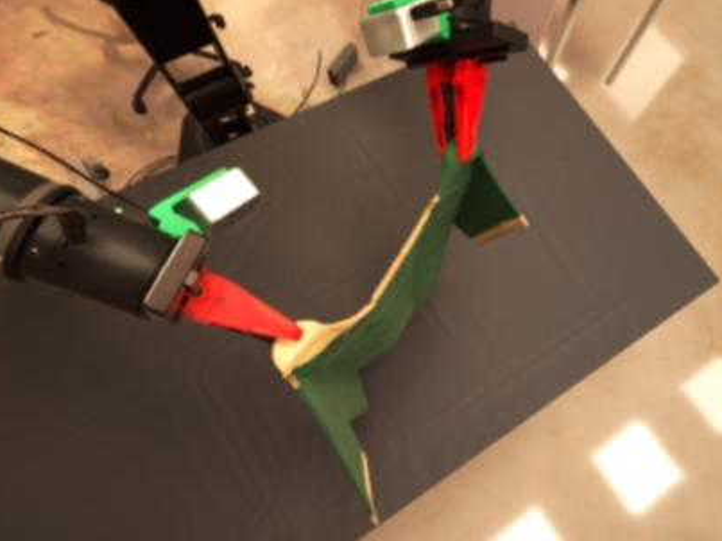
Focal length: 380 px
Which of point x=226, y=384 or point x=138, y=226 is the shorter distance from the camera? point x=138, y=226
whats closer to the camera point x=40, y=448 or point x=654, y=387 point x=40, y=448
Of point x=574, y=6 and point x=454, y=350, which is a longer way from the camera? point x=574, y=6
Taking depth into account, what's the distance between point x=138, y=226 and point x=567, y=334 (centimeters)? 77.1
